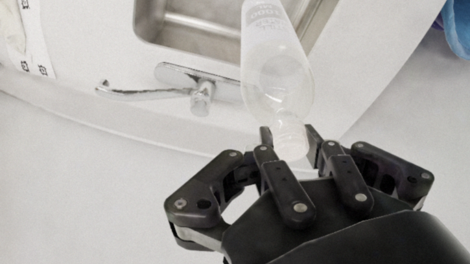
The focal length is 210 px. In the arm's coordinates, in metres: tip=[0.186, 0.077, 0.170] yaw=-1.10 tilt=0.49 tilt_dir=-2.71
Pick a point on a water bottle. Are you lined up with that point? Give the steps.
Water bottle: pixel (282, 64)
Spot straight below the gripper: (275, 78)
Gap right in the image ≈ -0.001 m
Gap up in the image ≈ 0.042 m
Image right, in the arm's axes = (cos(yaw), sin(yaw)) = (cos(-1.10), sin(-1.10)) = (0.454, -0.891)
Image up, in the arm's axes = (-sin(yaw), cos(yaw)) = (0.891, 0.454)
Move = gap right * image right + gap up * image up = -0.001 * (0.454, -0.891) + 0.042 * (0.891, 0.454) = (0.037, 0.020) m
New position = tip + move = (0.186, 0.077) + (0.037, 0.020) = (0.223, 0.097) m
Length of the move = sqrt(0.037^2 + 0.020^2) = 0.042 m
Lined up (within 0.02 m)? 0.042 >= 0.02, so no
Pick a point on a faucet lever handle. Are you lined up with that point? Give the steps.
Faucet lever handle: pixel (199, 99)
Spot straight below the gripper: (275, 78)
Gap right in the image ≈ -0.123 m
Gap up in the image ≈ -0.124 m
Image right, in the arm's axes = (cos(yaw), sin(yaw)) = (cos(-1.10), sin(-1.10)) = (0.454, -0.891)
Image up, in the arm's axes = (-sin(yaw), cos(yaw)) = (0.891, 0.454)
Move = gap right * image right + gap up * image up = -0.123 * (0.454, -0.891) + (-0.124) * (0.891, 0.454) = (-0.166, 0.053) m
New position = tip + move = (0.186, 0.077) + (-0.166, 0.053) = (0.020, 0.130) m
Length of the move = sqrt((-0.166)^2 + 0.053^2) = 0.174 m
Lined up (within 0.02 m)? 0.174 >= 0.02, so no
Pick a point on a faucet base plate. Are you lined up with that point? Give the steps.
Faucet base plate: pixel (163, 72)
Spot straight below the gripper: (275, 78)
Gap right in the image ≈ -0.222 m
Gap up in the image ≈ -0.118 m (as if seen from straight overhead; perspective puts the point's pixel above the landing spot)
Image right, in the arm's axes = (cos(yaw), sin(yaw)) = (cos(-1.10), sin(-1.10)) = (0.454, -0.891)
Image up, in the arm's axes = (-sin(yaw), cos(yaw)) = (0.891, 0.454)
Move = gap right * image right + gap up * image up = -0.222 * (0.454, -0.891) + (-0.118) * (0.891, 0.454) = (-0.206, 0.144) m
New position = tip + move = (0.186, 0.077) + (-0.206, 0.144) = (-0.020, 0.221) m
Length of the move = sqrt((-0.206)^2 + 0.144^2) = 0.251 m
Lined up (within 0.02 m)? 0.251 >= 0.02, so no
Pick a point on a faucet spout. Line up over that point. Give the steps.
Faucet spout: pixel (133, 96)
Spot straight below the gripper: (275, 78)
Gap right in the image ≈ -0.236 m
Gap up in the image ≈ -0.087 m
Image right, in the arm's axes = (cos(yaw), sin(yaw)) = (cos(-1.10), sin(-1.10)) = (0.454, -0.891)
Image up, in the arm's axes = (-sin(yaw), cos(yaw)) = (0.891, 0.454)
Move = gap right * image right + gap up * image up = -0.236 * (0.454, -0.891) + (-0.087) * (0.891, 0.454) = (-0.185, 0.171) m
New position = tip + move = (0.186, 0.077) + (-0.185, 0.171) = (0.001, 0.248) m
Length of the move = sqrt((-0.185)^2 + 0.171^2) = 0.252 m
Already lined up (within 0.02 m)? 0.252 >= 0.02, so no
